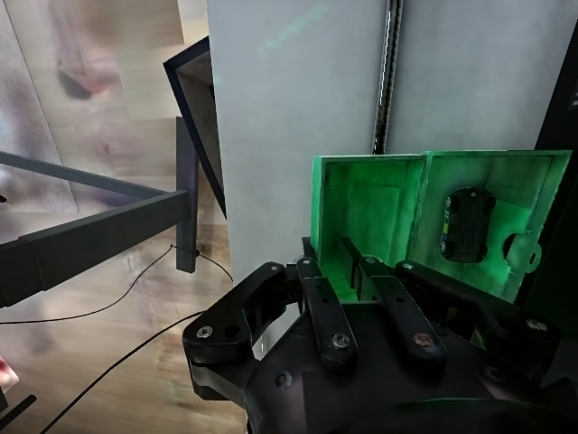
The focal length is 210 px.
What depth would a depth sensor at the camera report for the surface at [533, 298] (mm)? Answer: 145 mm.
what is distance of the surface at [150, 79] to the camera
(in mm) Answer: About 825 mm from the camera.
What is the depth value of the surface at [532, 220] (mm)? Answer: 147 mm or so.
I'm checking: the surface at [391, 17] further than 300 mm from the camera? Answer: no
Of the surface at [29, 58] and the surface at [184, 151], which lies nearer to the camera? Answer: The surface at [184, 151], it seems.
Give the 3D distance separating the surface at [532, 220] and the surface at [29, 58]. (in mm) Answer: Around 1611 mm.
